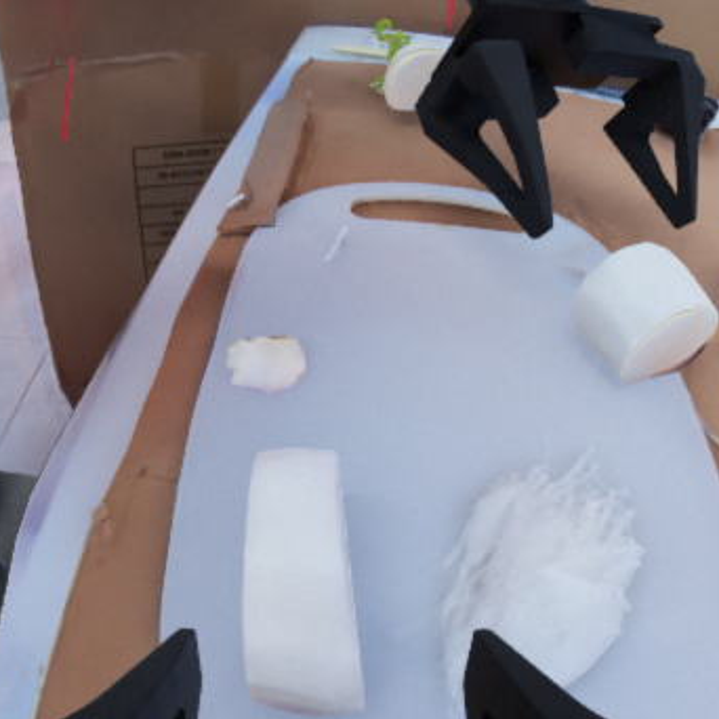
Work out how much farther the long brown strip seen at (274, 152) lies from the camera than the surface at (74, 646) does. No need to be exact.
Around 8 inches
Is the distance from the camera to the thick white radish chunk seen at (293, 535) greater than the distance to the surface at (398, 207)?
Nope
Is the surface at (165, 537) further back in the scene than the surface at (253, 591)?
Yep
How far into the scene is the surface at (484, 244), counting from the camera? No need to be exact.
Around 13 inches
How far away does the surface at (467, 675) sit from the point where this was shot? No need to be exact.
Around 4 inches
